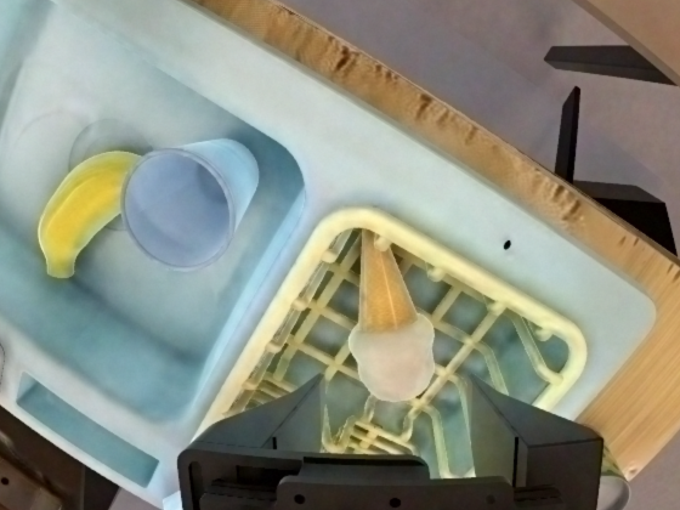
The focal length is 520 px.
1. Find the depth of the spot at (x=259, y=143). Tell me briefly.
Looks like 251 mm.
2. Distance of the spot at (x=17, y=305) relative to the yellow dish rack at (x=483, y=281)? Answer in a sentence.
The distance is about 245 mm.
3. So how far is the light blue cup at (x=194, y=200) from the yellow toy banana at (x=83, y=210)? Tell me briefly.
62 mm
4. Tell me the distance from the viewpoint to the light blue cup at (x=194, y=200). Answer in a sentence.
Its depth is about 250 mm.
5. What's the depth of the toy ice cream cone at (x=403, y=332) in this frame? Answer in a sentence.
It's 232 mm away.
6. Give me the direct distance from the toy ice cream cone at (x=403, y=332) to the spot at (x=499, y=352). Answer in a sentence.
They're about 76 mm apart.
7. Compare the depth of the yellow toy banana at (x=83, y=210) and the yellow dish rack at (x=483, y=281). Which is farther? Answer in a sentence.
The yellow toy banana is deeper.
8. What is the distance between the camera and the spot at (x=284, y=472)? Tell me briefly.
About 118 mm.
